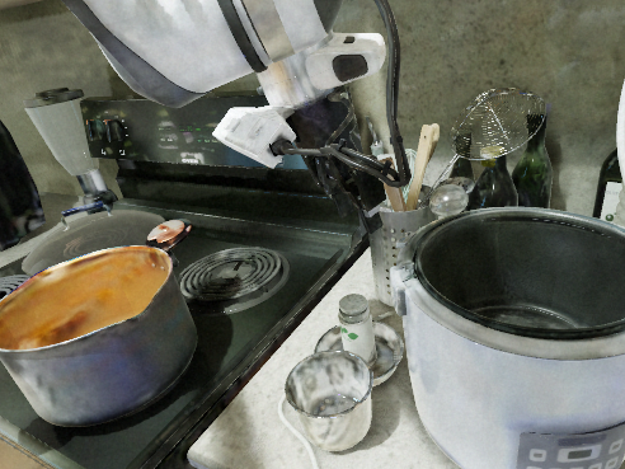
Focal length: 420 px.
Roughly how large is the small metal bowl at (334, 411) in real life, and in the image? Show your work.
Real size ≈ 11.8 cm
Opposite edges: (329, 349), (329, 451)
Size in pixels = 451 − 349 = 102 px
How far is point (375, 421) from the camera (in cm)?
54.1
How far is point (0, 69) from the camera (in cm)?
135.9
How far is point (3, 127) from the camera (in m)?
1.12
